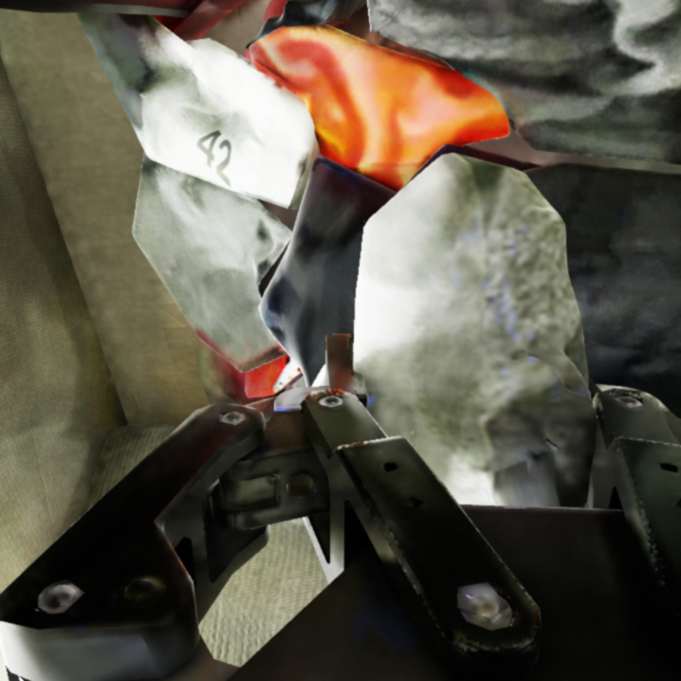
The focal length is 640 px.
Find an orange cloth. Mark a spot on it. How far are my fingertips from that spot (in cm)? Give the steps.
Where the fingertips would meet: at (431, 366), depth ≈ 16.7 cm
Orange cloth: at (355, 125), depth ≈ 35.6 cm
Ahead = object depth - fingertip depth = 35.6 - 16.7 = 18.9 cm
Right of the fingertips ≈ 0.1 cm
Down from the fingertips ≈ -13.0 cm
Straight-line distance = √(ahead² + right² + down²) = √(18.9² + 0.1² + (-13.0)²) = 22.9 cm
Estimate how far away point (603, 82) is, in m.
0.328
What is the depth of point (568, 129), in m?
0.335
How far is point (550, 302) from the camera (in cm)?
12.4
